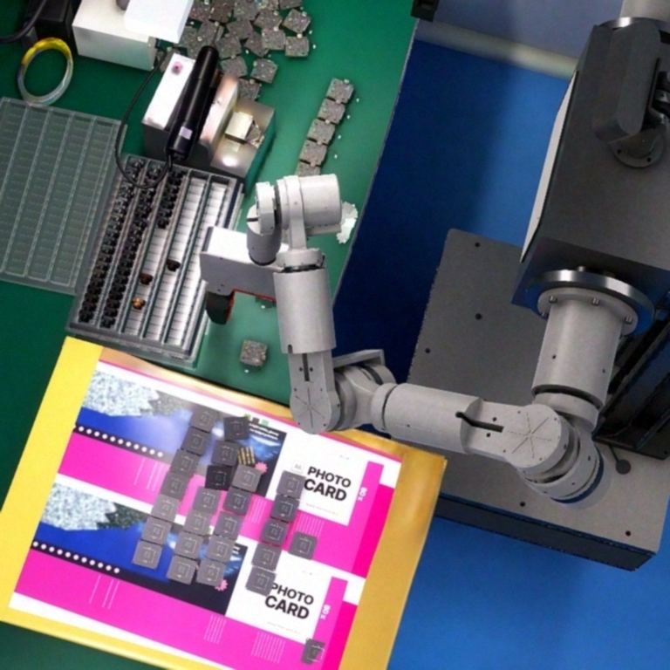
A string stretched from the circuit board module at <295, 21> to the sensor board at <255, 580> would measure 98 cm.
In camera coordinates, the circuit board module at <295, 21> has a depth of 265 cm.
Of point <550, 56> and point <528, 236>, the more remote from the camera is point <550, 56>.
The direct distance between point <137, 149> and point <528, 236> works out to 78 cm.
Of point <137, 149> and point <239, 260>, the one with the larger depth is point <137, 149>.
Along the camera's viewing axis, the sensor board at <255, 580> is 228 cm out.
